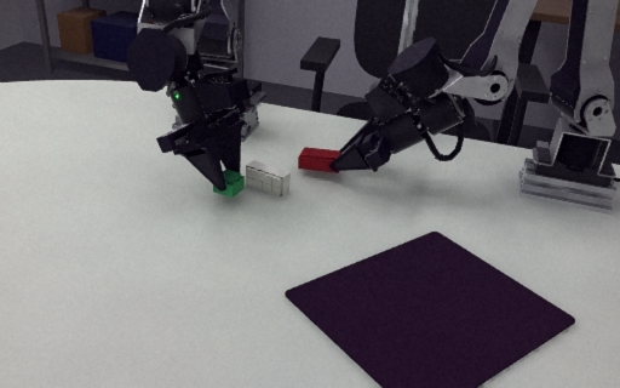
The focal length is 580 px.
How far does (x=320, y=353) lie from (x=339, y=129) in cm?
56.2

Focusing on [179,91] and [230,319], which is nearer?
[230,319]

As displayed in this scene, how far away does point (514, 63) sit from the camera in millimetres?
752

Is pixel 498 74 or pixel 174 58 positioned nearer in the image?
pixel 174 58

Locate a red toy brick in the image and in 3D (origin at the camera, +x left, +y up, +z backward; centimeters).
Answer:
(310, 161), at (-0.1, 4.9, -88.1)

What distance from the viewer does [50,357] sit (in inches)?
21.49

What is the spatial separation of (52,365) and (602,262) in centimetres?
65.7

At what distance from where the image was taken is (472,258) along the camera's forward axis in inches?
28.84

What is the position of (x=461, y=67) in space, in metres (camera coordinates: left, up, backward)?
(-0.198, 0.164, -0.756)

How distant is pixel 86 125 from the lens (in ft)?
3.260

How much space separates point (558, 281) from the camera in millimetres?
710

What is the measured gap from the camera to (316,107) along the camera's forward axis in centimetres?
176.5

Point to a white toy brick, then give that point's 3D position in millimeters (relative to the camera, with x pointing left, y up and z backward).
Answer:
(264, 177), at (65, 23, -830)

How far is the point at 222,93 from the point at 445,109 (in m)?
0.294

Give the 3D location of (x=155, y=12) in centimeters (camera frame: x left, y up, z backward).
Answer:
(19.0, 22.3, -71.7)

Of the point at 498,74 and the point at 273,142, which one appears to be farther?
the point at 273,142

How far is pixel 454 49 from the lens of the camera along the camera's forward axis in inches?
71.08

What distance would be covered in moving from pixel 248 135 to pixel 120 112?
0.814 feet

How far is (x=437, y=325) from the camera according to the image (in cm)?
62.0

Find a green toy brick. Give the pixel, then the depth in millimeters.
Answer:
(233, 180), 787 millimeters
